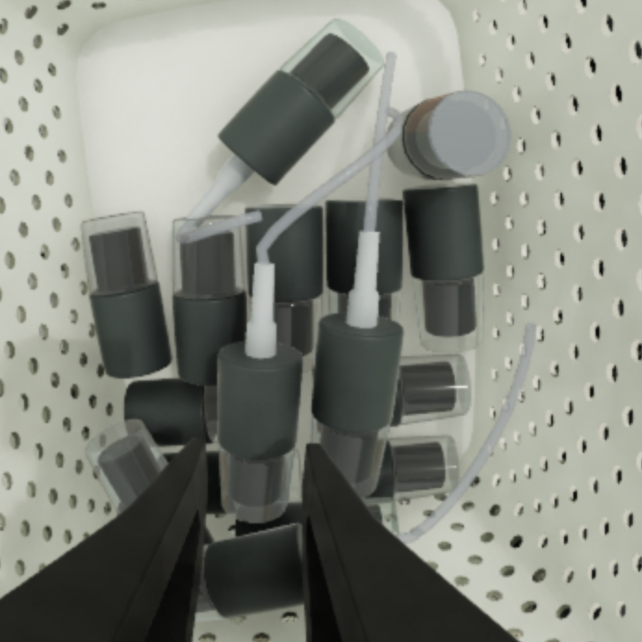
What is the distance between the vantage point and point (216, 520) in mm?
158

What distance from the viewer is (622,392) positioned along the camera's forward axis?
10.1cm

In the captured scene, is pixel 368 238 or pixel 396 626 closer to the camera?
pixel 396 626

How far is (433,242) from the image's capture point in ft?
0.42

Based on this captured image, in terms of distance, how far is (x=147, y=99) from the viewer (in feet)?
0.44

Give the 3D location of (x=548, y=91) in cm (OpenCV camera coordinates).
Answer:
(5.2, -5.2, 10.6)

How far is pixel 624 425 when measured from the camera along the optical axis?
0.10m

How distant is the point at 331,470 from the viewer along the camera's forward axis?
9.1 cm

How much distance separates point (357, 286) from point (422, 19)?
0.263ft

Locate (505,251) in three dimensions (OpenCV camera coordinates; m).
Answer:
(0.049, -0.019, 0.136)

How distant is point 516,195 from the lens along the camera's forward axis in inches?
4.97

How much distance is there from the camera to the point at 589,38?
89mm

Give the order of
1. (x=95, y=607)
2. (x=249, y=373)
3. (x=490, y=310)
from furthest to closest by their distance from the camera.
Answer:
(x=490, y=310) → (x=249, y=373) → (x=95, y=607)

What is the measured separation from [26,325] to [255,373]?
58 millimetres

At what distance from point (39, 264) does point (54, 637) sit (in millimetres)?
103

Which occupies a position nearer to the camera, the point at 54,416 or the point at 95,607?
the point at 95,607

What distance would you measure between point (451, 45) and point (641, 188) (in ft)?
0.24
